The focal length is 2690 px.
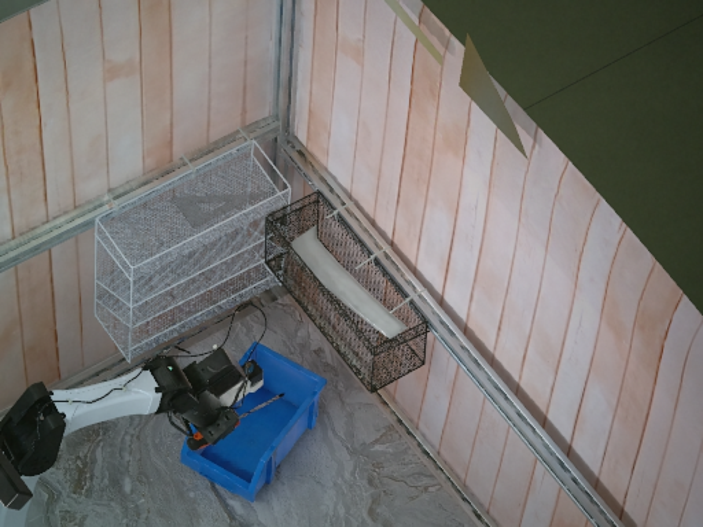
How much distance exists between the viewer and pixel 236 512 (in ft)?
15.305

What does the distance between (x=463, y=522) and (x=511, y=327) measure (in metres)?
0.487

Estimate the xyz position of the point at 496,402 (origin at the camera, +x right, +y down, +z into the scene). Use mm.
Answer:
(237, 228, 4393)

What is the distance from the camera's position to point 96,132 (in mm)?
4391

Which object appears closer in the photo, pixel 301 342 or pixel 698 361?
pixel 698 361

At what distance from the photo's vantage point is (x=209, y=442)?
4477mm

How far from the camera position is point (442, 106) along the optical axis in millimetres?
4177

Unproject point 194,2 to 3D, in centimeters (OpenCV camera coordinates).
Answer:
(-25.1, -41.7, 428.7)

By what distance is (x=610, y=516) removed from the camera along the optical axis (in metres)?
4.251

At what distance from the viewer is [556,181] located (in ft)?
13.068

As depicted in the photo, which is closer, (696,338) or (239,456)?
(696,338)

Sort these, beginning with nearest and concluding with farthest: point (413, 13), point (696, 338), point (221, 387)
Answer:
point (696, 338)
point (413, 13)
point (221, 387)

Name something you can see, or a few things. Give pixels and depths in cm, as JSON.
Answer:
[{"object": "pale curved strip", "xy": [374, 312], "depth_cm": 448.1}, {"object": "grey set square", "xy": [181, 203], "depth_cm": 456.6}, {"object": "black wire basket", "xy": [376, 352], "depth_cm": 444.5}, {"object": "white wire basket shelf", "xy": [135, 283], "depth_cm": 470.9}]

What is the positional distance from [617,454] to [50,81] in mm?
1065

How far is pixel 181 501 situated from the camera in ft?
15.332

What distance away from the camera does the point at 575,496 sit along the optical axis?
4277 millimetres

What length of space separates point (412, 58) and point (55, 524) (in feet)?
3.538

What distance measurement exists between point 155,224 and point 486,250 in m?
0.687
